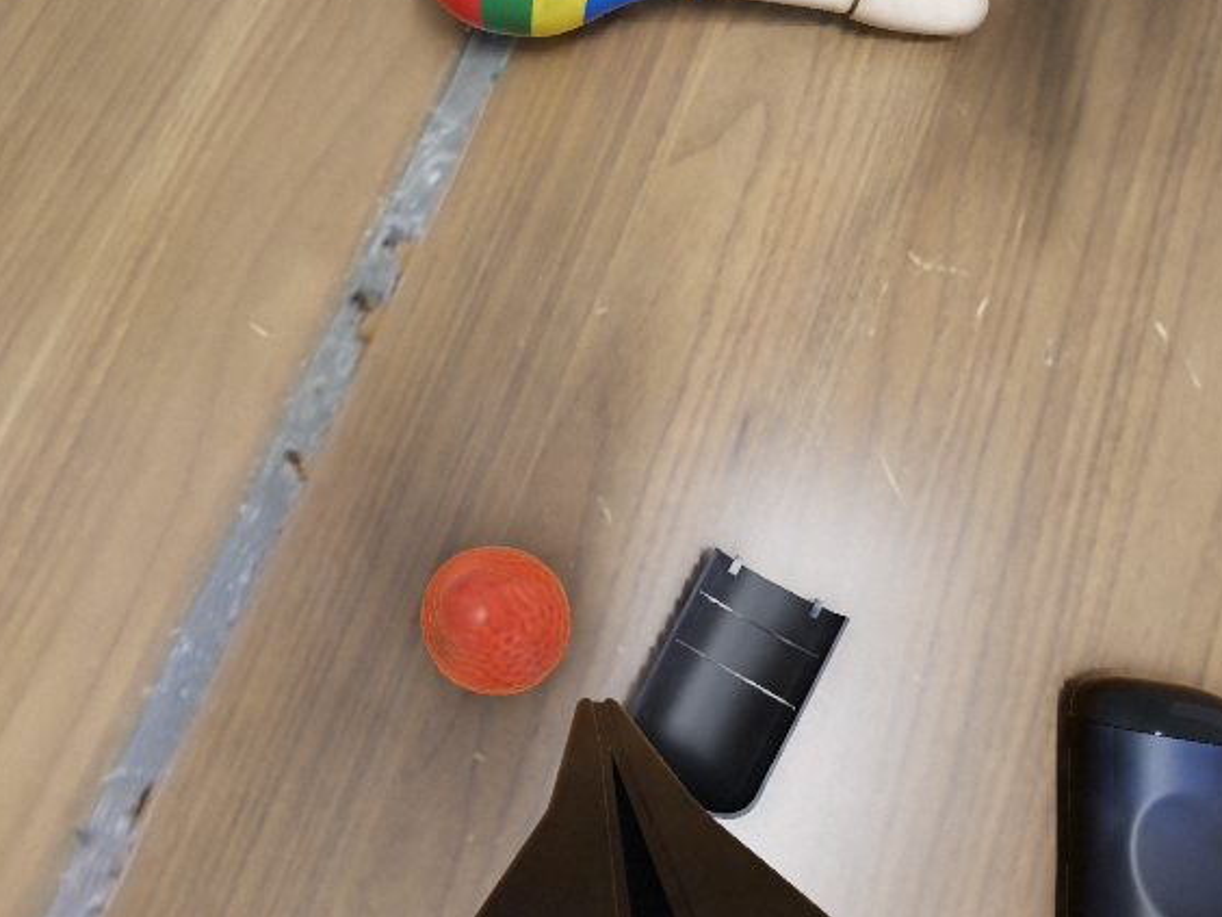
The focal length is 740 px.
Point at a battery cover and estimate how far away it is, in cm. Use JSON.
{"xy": [722, 673], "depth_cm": 22.0}
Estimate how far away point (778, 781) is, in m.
0.214
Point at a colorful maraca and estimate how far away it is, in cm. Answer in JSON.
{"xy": [503, 1], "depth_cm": 23.5}
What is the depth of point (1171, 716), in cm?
19.1
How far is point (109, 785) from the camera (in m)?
0.228
